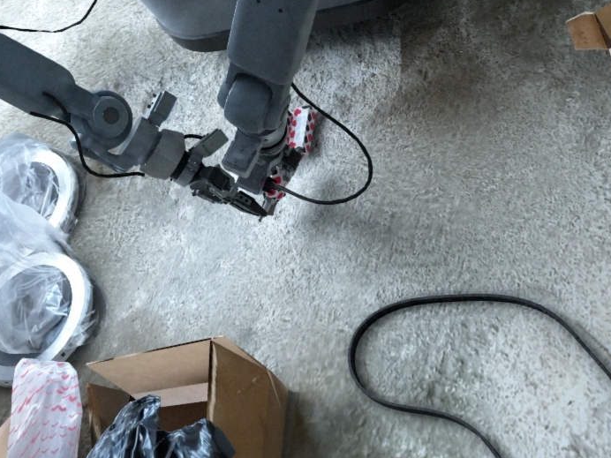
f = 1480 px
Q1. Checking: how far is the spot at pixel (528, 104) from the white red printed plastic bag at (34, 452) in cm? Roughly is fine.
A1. About 92 cm apart.

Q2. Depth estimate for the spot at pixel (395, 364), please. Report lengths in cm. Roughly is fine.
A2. It's roughly 216 cm from the lens.

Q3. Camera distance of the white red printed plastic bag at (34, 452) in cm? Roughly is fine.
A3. Estimated at 224 cm.

